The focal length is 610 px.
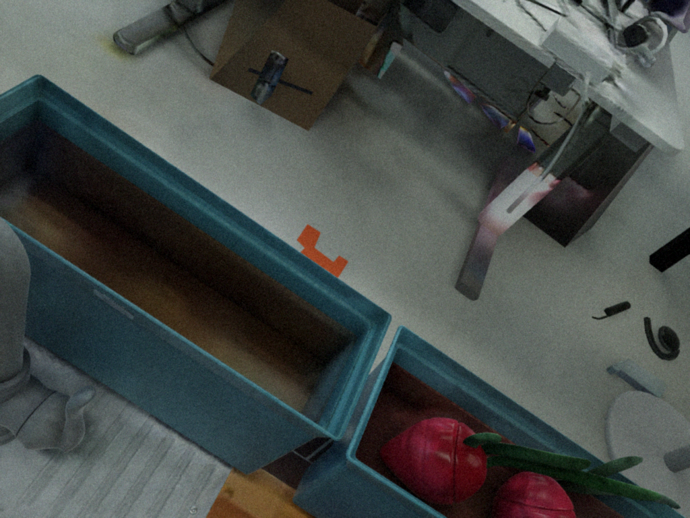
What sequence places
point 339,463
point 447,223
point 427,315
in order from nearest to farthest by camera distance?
point 339,463 → point 427,315 → point 447,223

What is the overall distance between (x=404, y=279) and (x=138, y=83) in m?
0.804

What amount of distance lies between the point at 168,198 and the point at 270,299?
0.091m

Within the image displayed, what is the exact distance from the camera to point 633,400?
5.336 ft

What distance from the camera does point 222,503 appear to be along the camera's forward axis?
17.22 inches

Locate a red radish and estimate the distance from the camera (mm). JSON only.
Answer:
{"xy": [445, 463], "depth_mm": 345}

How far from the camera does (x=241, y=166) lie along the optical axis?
1.473 metres

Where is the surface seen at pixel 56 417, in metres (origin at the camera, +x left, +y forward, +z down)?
(0.172, 0.361, 0.094)

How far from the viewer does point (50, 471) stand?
1.312 ft

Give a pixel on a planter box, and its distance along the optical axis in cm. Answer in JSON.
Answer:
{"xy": [108, 233], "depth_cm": 39.6}

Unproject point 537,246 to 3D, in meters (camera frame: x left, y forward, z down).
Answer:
(-0.596, 1.884, -0.039)

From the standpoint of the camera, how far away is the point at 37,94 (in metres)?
0.365

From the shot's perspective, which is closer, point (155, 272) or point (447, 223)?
point (155, 272)

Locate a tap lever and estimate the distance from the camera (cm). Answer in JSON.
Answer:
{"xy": [38, 434], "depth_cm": 35.6}

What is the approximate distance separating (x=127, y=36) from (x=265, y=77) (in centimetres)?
34.6

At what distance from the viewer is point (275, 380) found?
15.45 inches

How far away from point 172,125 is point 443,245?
2.513ft

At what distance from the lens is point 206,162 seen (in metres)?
1.428

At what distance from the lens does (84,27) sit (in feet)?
4.898

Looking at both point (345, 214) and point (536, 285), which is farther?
point (536, 285)
